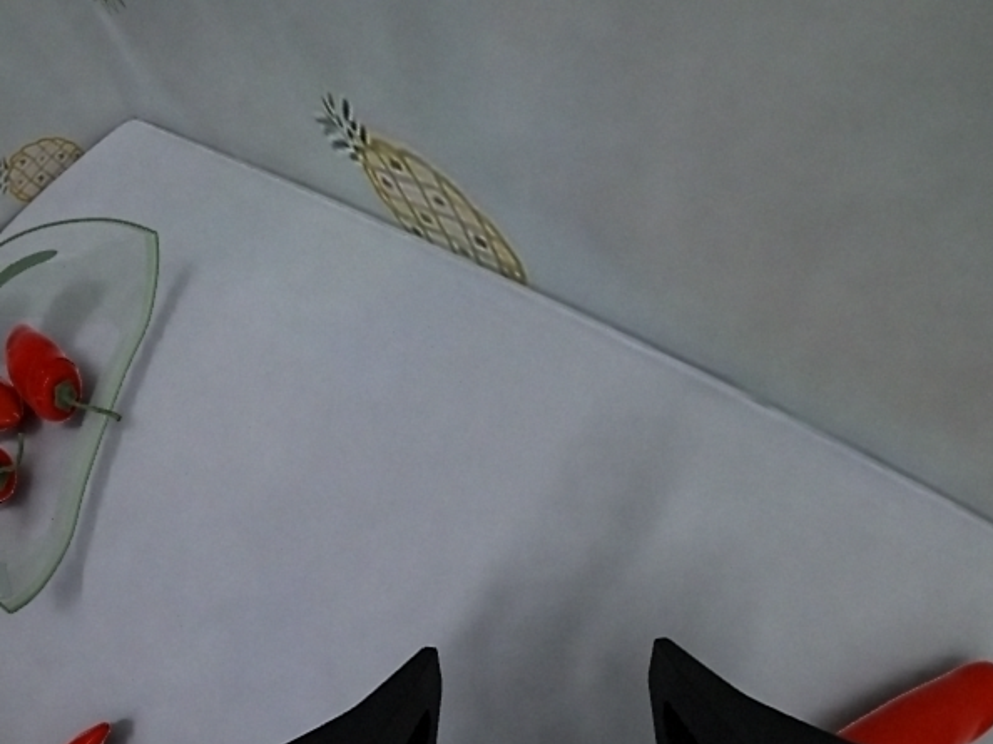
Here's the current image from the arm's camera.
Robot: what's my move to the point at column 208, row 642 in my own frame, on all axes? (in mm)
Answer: left 143 mm / down 66 mm / forward 51 mm
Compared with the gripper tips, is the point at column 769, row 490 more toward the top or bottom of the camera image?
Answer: top
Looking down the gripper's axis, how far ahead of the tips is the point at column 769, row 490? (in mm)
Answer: about 107 mm
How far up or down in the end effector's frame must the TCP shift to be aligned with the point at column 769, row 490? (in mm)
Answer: down 11 mm
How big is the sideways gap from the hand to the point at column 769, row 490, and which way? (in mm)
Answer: right 105 mm
